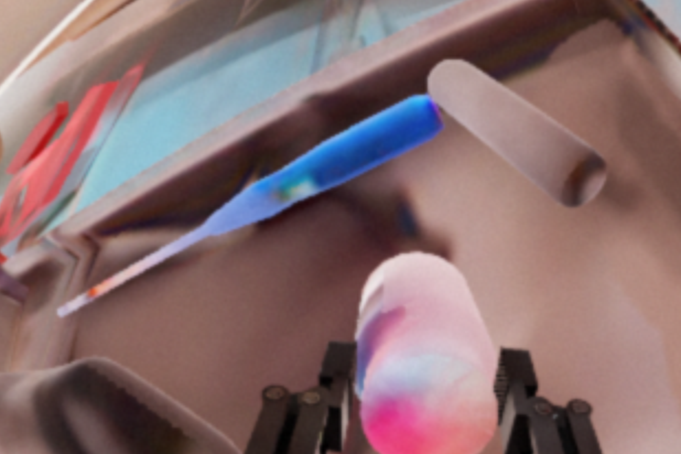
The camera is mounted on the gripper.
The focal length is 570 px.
Measured only along the gripper's pointing direction, how far away from the fingertips is the grey-brown cylinder @ (532, 139)? Give it in mm.
Answer:
143 mm
Measured only along the gripper's pointing direction, how far away from the fingertips is the blue screwdriver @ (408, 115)? Give it in mm.
Answer:
205 mm
how to center the jaws on the blue screwdriver? left or right, up or down, how much
Give it in mm.
Answer:
13 mm left, 23 mm up
What translation, sideways and vertical only, points the jaws at the grey-brown cylinder @ (532, 139)? Give it in mm.
Answer:
53 mm right, 27 mm up
